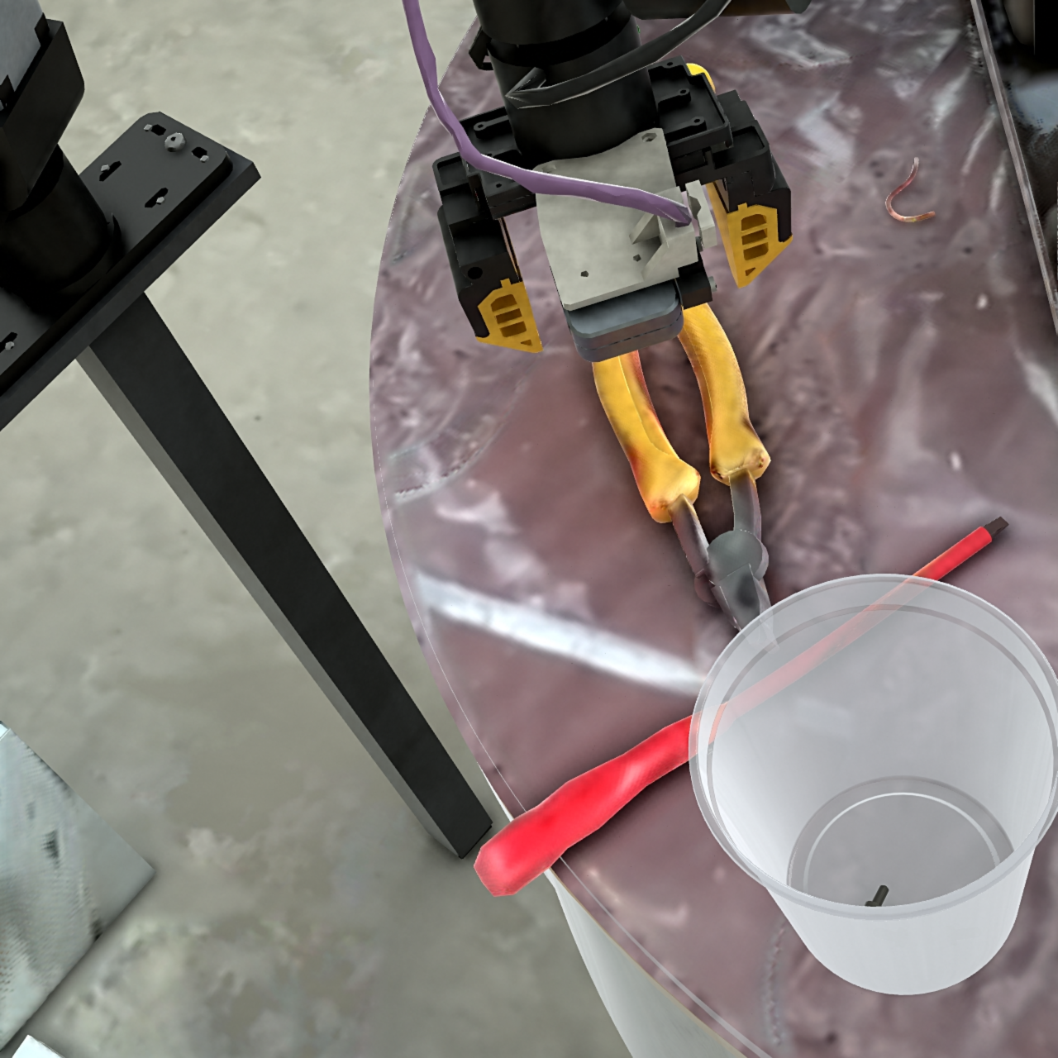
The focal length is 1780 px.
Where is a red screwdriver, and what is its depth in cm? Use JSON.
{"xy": [524, 834], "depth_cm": 68.2}
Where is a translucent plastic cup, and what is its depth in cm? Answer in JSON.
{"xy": [880, 783], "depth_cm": 68.1}
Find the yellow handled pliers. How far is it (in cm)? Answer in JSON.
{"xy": [721, 386], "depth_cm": 77.4}
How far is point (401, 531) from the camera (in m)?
0.80
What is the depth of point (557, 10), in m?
0.64
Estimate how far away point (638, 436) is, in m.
0.77
